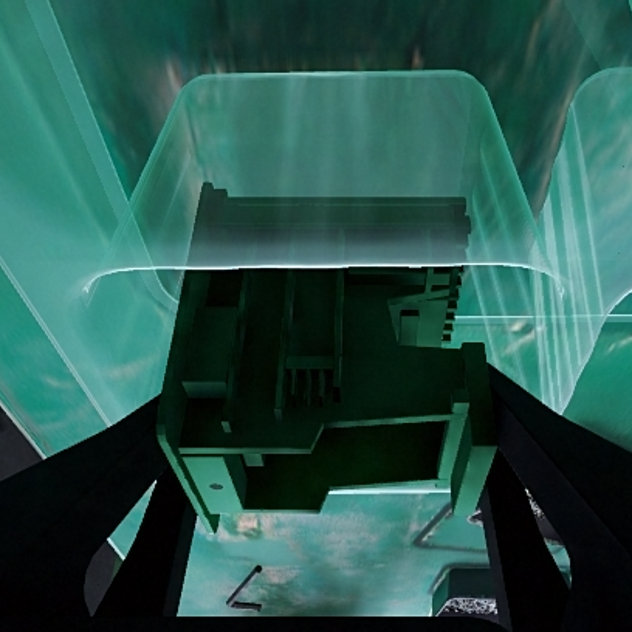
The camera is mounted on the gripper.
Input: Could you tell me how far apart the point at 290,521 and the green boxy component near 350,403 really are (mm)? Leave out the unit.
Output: 280
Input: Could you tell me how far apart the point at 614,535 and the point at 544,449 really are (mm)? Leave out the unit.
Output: 22
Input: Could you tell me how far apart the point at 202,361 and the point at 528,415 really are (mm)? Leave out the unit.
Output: 58
